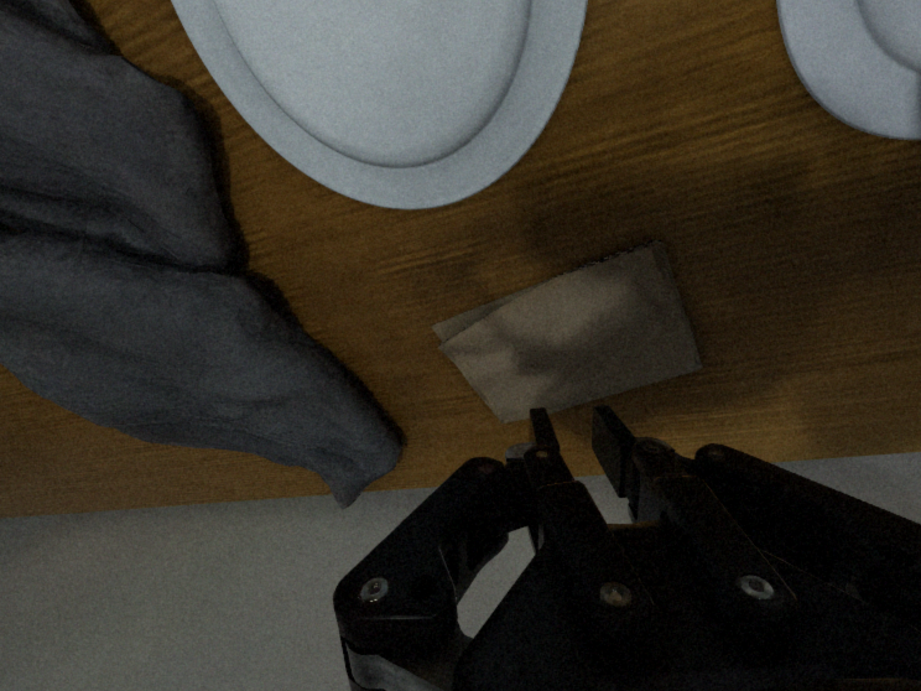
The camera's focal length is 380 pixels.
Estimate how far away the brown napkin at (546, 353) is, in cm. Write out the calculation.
Actual span ~ 16.0 cm
Opposite edges: (469, 383), (680, 302)
Span in the image = sqrt((680 - 469)**2 + (383 - 302)**2) = 226 px
Distance = focal length * actual span / span in the image = 380 * 16.0 / 226 = 26.9 cm
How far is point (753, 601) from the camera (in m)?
0.065
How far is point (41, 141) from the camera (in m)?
0.173
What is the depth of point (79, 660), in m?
0.402
